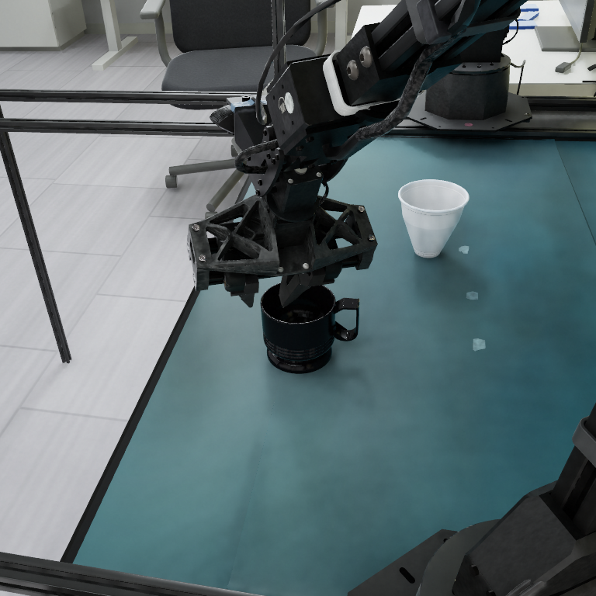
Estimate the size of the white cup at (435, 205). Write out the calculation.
Physical span ≈ 8.3 cm
Edge pixels: (429, 179), (444, 244)
Span in pixels = √((444 − 429)² + (244 − 179)²) = 67 px
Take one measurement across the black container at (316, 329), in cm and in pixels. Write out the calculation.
Physical span ≈ 9.7 cm
Edge pixels: (262, 328), (358, 328)
Span in pixels = 358 − 262 = 96 px
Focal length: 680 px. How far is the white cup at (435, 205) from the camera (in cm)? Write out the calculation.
Depth = focal length × physical span ÷ span in pixels = 680 × 8.3 ÷ 67 = 84.2 cm
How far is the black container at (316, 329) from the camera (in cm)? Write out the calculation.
Depth = focal length × physical span ÷ span in pixels = 680 × 9.7 ÷ 96 = 68.7 cm
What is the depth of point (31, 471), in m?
1.547
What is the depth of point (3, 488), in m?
1.512
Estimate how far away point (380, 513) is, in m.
0.537
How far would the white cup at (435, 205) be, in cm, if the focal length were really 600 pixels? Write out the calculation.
Depth = focal length × physical span ÷ span in pixels = 600 × 8.3 ÷ 67 = 74.3 cm
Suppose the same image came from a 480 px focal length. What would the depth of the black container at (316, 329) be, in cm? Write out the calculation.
Depth = focal length × physical span ÷ span in pixels = 480 × 9.7 ÷ 96 = 48.5 cm
